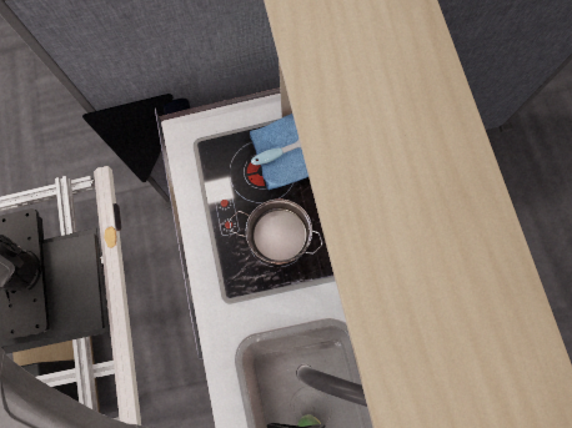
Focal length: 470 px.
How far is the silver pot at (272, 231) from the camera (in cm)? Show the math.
Actual size: about 10.0 cm
Edge pixels: (247, 242), (310, 220)
Size in the image = sqrt((310 - 247)^2 + (242 - 220)^2) = 67 px
Distance from the camera = focal length * actual size / size in the image = 470 * 10.0 / 67 = 70.1 cm
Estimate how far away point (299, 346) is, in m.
0.751
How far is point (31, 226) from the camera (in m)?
0.755
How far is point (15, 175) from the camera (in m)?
1.537
